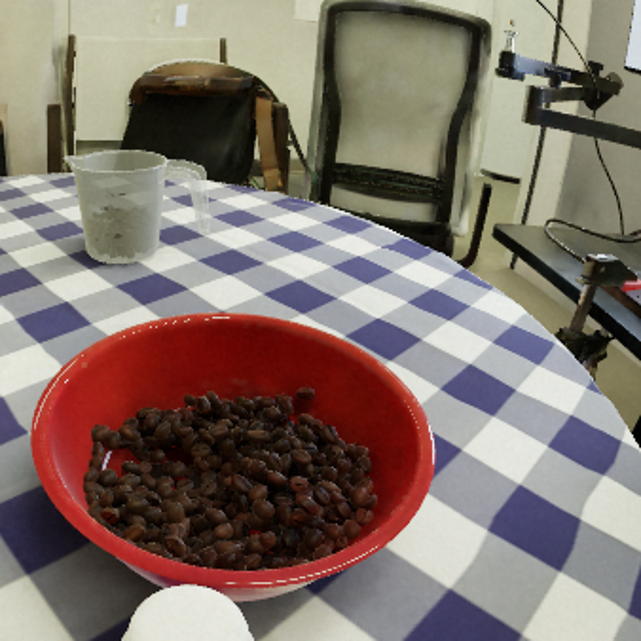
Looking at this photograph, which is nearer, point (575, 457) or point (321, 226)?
point (575, 457)

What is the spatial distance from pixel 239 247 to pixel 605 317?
35.6 centimetres

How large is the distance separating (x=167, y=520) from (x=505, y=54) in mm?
710

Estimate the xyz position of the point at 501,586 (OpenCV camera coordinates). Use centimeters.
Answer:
(8.6, 11.8, 22.0)

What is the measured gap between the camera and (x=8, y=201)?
0.558m

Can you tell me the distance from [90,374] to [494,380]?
26.3 centimetres

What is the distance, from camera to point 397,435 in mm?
237

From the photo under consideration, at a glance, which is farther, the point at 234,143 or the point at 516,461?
the point at 234,143

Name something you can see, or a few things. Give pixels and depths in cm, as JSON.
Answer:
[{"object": "red bowl", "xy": [249, 351], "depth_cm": 28.5}, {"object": "translucent container", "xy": [120, 236], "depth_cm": 42.7}]

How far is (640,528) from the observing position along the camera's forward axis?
0.842 ft

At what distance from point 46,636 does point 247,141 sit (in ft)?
3.730

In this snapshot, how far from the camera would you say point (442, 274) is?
0.515 metres

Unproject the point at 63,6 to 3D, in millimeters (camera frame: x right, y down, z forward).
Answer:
(-677, -889, 1229)

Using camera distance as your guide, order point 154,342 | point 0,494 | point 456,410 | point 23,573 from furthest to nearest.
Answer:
point 456,410
point 154,342
point 0,494
point 23,573

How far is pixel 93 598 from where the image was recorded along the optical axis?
184 mm

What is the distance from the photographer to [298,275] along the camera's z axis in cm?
46.8

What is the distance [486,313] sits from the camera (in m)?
0.454

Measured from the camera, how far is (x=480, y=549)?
239mm
